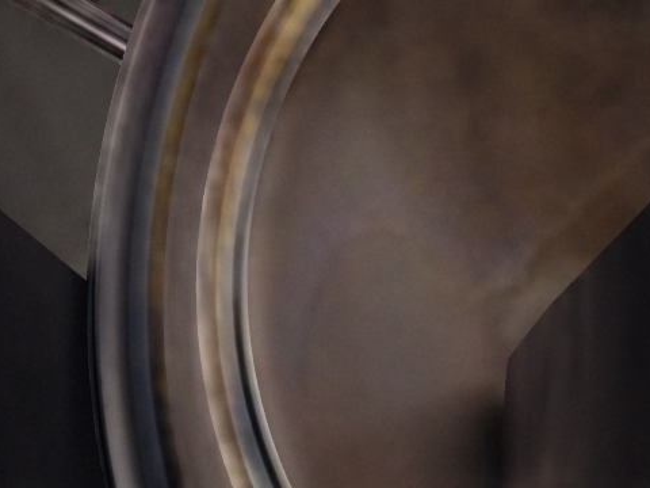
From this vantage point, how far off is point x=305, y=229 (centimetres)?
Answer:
8.3 cm.
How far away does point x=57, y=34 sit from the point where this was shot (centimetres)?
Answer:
9.9 cm.
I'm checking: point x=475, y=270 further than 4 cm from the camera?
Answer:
Yes.
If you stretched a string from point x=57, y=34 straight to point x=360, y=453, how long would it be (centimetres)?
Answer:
5.0 cm.
